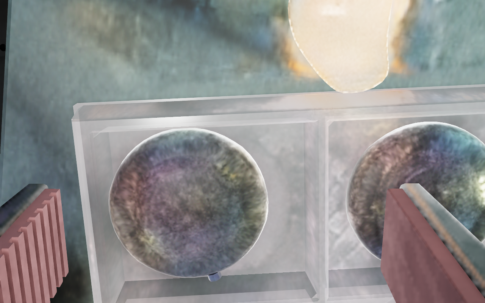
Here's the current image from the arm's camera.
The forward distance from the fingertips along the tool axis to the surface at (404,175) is 3 centimetres.
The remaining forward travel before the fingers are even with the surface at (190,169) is 3 centimetres.
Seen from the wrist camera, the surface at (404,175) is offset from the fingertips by 5 centimetres right.
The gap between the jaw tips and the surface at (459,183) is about 7 centimetres.
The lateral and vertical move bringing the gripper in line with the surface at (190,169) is 1 centimetre left and 0 centimetres up.
